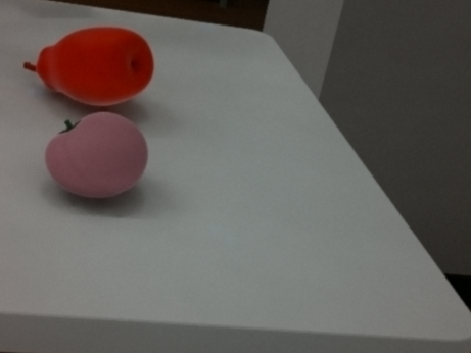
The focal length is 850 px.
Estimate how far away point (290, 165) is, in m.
0.648
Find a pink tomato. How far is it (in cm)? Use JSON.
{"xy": [93, 153], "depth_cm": 52.0}
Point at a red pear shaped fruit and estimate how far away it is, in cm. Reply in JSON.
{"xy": [93, 51], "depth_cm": 63.2}
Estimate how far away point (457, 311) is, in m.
0.499
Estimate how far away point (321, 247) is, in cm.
53.9
